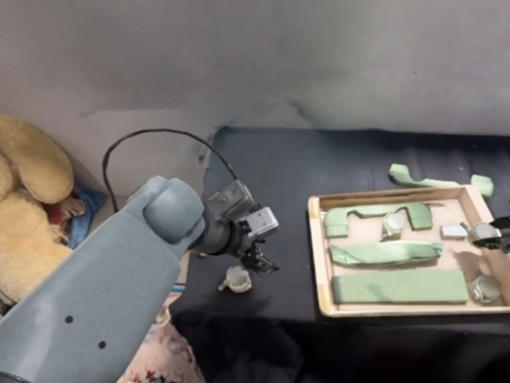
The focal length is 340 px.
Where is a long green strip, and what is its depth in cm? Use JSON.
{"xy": [369, 257], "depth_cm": 74.8}
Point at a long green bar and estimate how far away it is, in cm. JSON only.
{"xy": [451, 284], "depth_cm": 71.3}
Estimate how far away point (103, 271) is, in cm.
29.8
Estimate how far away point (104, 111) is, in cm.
105.5
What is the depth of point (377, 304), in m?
0.713
